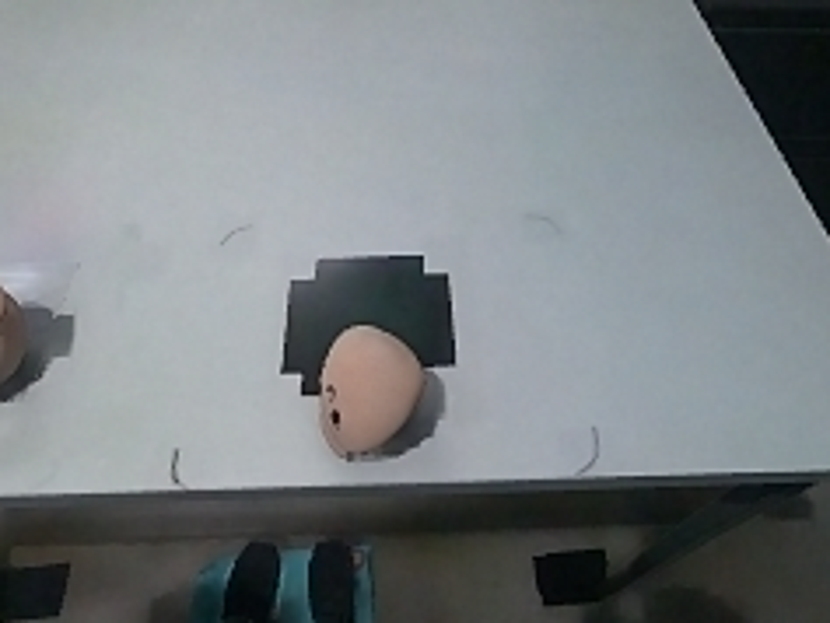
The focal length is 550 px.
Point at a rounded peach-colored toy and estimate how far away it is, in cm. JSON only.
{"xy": [383, 376], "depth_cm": 37.3}
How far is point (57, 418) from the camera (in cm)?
43.9
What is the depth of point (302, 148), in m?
0.620
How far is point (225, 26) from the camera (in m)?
0.753
